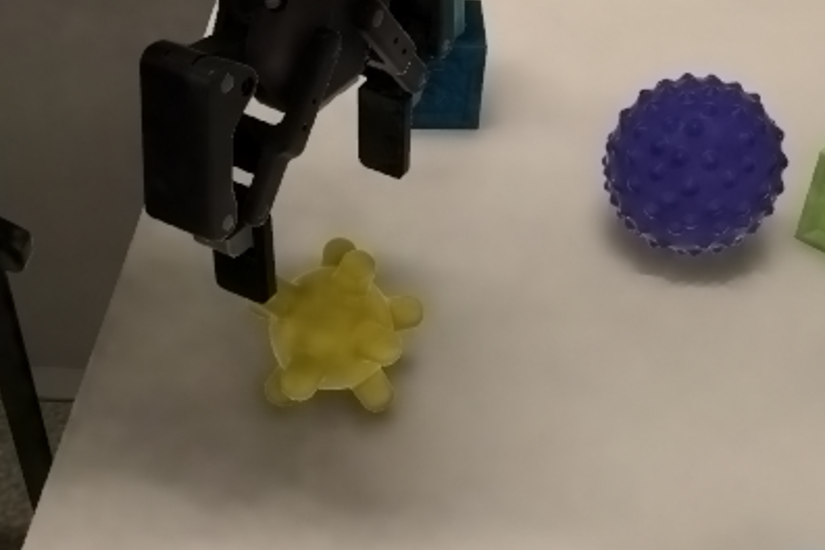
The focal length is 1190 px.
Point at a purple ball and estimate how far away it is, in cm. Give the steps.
Position in the image: (713, 184)
Opposite edges: (681, 254), (708, 75)
Size in pixels = √((708 − 681)² + (254 − 75)²) = 181 px
Physical size ≈ 8.4 cm
Depth = focal length × physical size / size in pixels = 1190 × 8.4 / 181 = 55.2 cm
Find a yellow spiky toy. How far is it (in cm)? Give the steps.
Position in the image: (319, 313)
Opposite edges: (330, 389), (339, 237)
Size in pixels = √((339 − 330)² + (389 − 237)²) = 152 px
Physical size ≈ 6.4 cm
Depth = focal length × physical size / size in pixels = 1190 × 6.4 / 152 = 50.1 cm
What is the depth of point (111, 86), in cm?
110.3
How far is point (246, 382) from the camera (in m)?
0.501
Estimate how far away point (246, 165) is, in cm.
39.4
